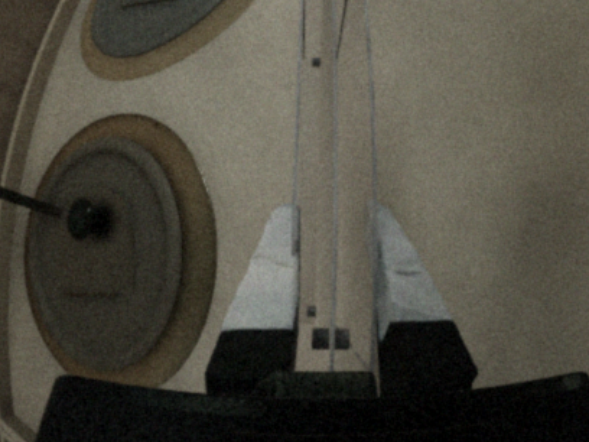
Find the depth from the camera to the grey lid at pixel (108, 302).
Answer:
~321 millimeters
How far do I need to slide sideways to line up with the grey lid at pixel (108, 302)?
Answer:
Left 205 millimeters
